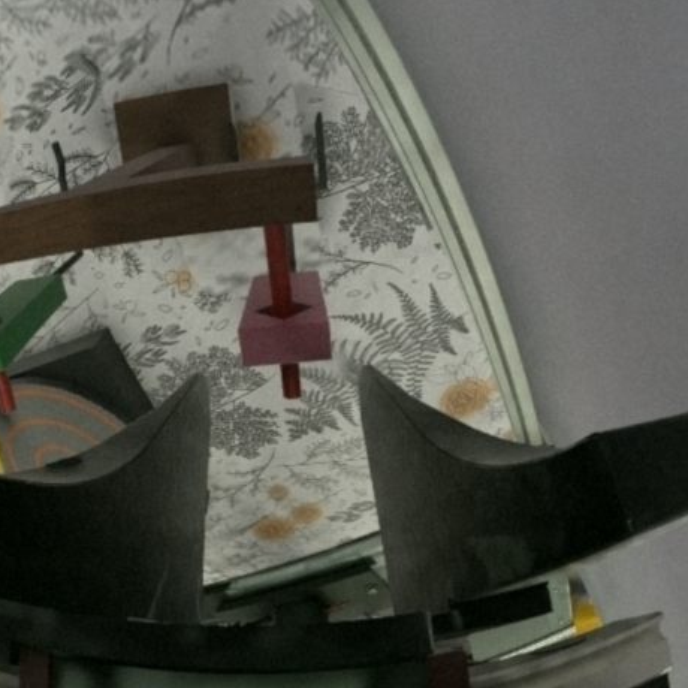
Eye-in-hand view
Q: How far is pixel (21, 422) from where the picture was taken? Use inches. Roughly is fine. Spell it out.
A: Eleven inches
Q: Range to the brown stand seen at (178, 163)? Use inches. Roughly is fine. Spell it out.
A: Seven inches
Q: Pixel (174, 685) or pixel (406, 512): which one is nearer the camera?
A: Pixel (174, 685)
